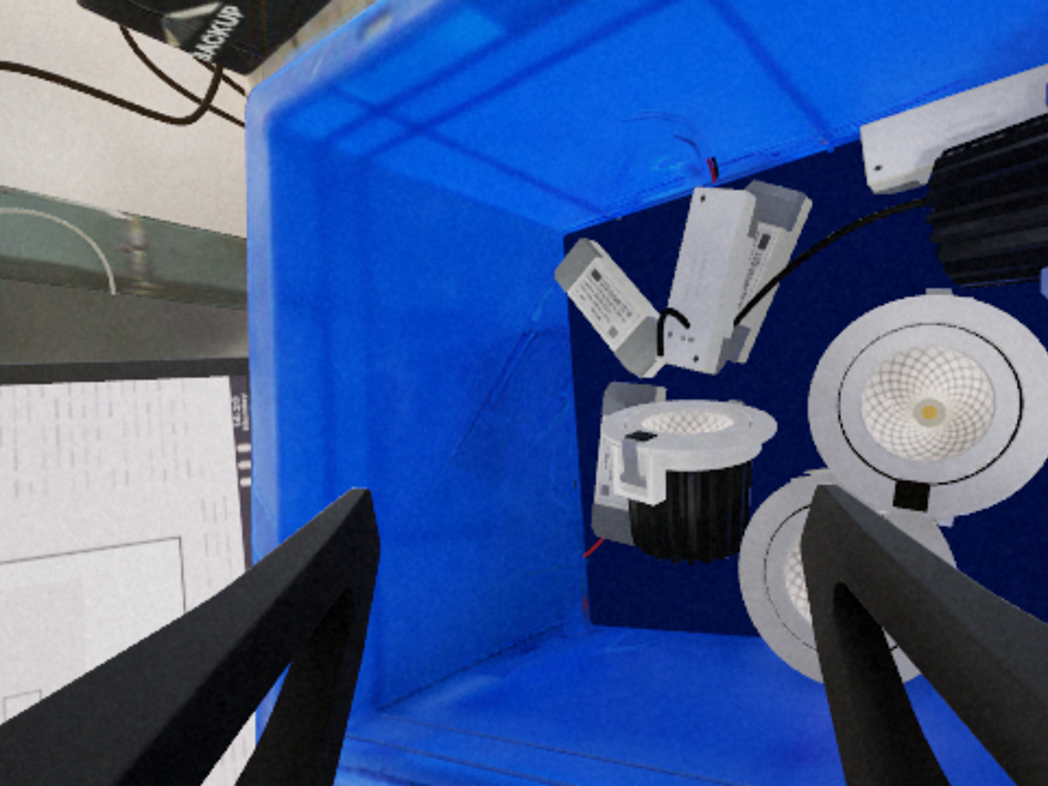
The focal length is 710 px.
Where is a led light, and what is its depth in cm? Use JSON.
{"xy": [915, 424], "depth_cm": 29.3}
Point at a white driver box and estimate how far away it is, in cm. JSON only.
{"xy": [629, 306], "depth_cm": 41.3}
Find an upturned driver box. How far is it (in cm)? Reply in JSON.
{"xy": [719, 267], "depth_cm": 35.8}
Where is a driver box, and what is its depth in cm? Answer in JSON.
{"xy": [769, 239], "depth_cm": 36.5}
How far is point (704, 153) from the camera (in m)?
0.364
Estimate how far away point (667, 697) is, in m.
0.298
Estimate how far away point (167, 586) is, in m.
0.422
